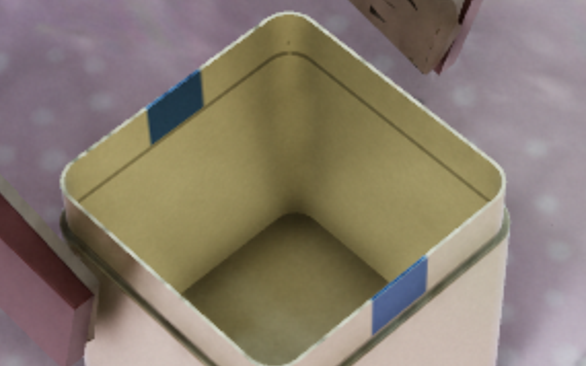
Quick one: depth of the spot at (x=235, y=151)?
Answer:
Its depth is about 32.5 centimeters.
Quick one: depth of the spot at (x=33, y=225)?
Answer:
Its depth is about 29.7 centimeters.
Quick one: depth of the square tin seen at (x=301, y=364)?
Answer:
Its depth is about 27.7 centimeters.
Quick one: depth of the spot at (x=547, y=21)?
Answer:
Its depth is about 37.1 centimeters.
Quick one: depth of the spot at (x=212, y=200)?
Answer:
Its depth is about 32.9 centimeters.
